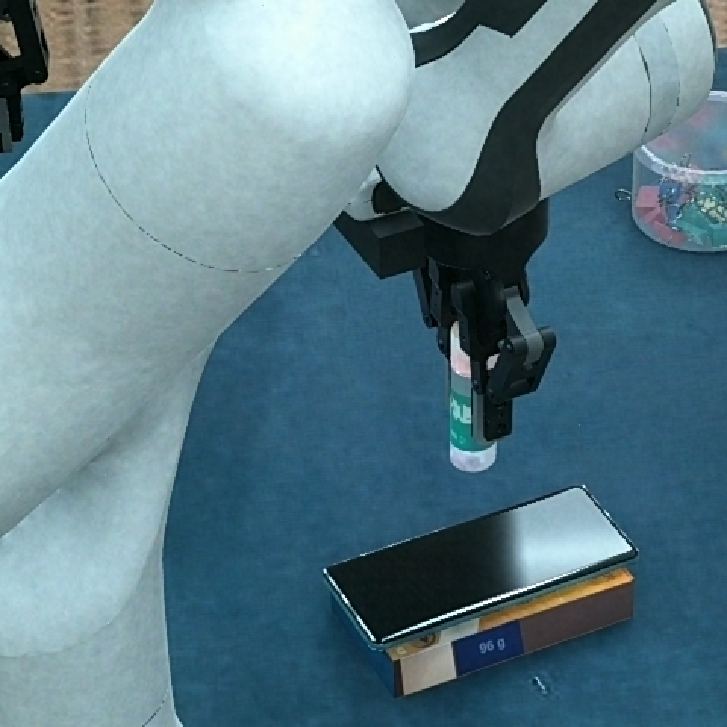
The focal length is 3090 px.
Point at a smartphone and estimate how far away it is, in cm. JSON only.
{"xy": [547, 530], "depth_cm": 175.4}
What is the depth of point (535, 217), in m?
1.58
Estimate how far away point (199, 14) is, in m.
1.15
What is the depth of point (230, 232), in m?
1.19
